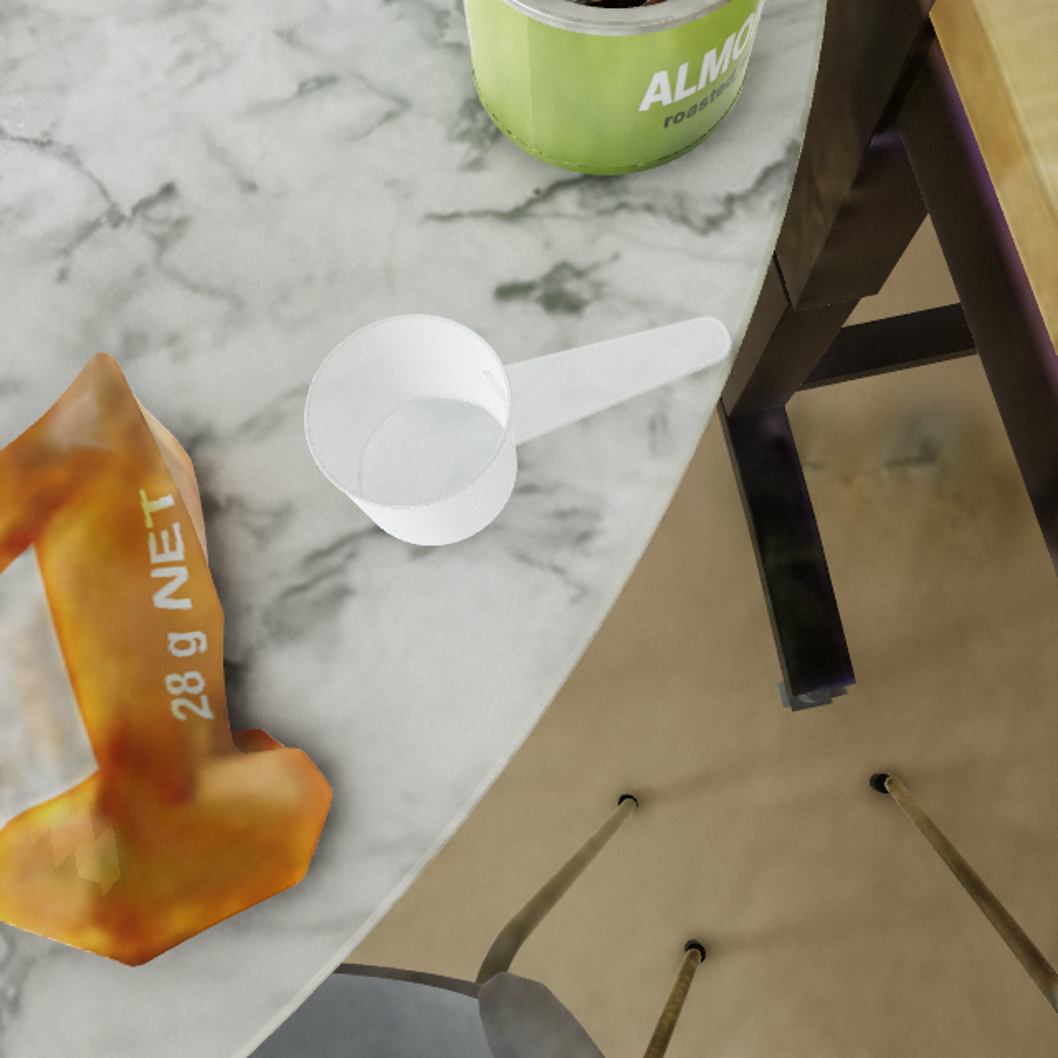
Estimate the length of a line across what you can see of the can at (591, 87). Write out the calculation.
Actual size: about 7.7 cm
Endpoints: (476, 87), (742, 87)
Apparent size = 742 - 476 = 266 px
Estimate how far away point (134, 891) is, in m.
0.199
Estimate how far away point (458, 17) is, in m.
0.281
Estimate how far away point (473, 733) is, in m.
0.233
